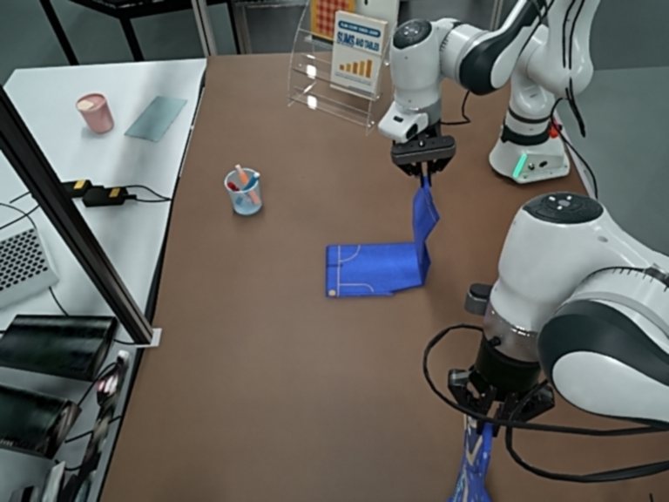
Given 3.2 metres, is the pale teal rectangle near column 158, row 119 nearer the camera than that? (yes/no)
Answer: yes
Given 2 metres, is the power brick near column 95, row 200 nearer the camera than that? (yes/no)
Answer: yes
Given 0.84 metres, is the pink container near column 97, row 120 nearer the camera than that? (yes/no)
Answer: no
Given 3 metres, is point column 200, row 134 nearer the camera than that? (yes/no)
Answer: yes
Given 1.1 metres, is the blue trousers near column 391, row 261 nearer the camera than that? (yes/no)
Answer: no
